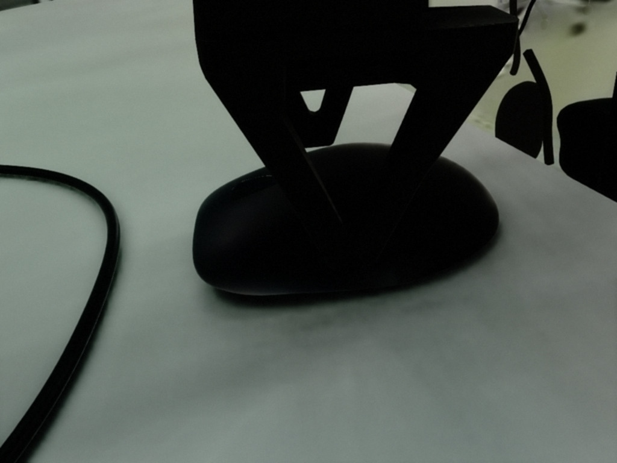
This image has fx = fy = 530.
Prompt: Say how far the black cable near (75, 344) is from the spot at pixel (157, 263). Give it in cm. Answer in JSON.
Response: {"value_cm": 5.1}

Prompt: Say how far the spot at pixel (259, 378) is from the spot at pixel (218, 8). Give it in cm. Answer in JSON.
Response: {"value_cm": 10.1}

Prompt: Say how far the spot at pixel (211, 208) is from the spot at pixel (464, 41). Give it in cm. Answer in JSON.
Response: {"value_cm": 11.4}

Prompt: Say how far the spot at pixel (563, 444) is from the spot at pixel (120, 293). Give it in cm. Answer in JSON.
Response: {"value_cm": 15.2}

